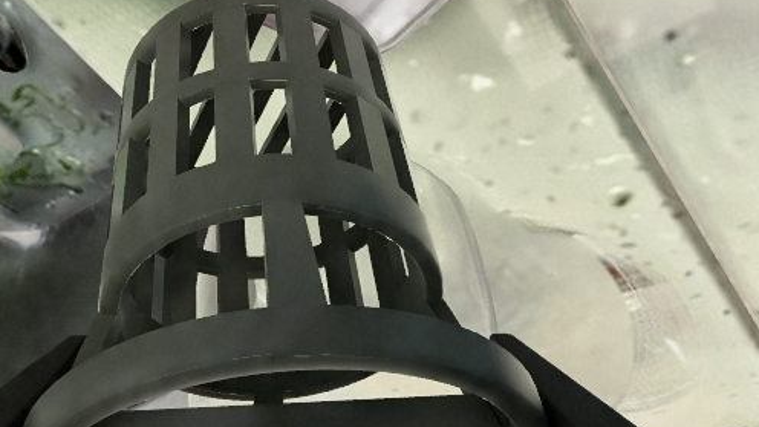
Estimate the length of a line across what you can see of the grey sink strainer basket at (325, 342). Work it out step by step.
Real size ~ 5.0 cm
Edge pixels: (104, 250), (527, 371)
Apparent size = sqrt((527 - 104)**2 + (371 - 250)**2) = 440 px
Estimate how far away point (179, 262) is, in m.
0.128
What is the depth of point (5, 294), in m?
0.465
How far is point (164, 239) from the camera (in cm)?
9.0
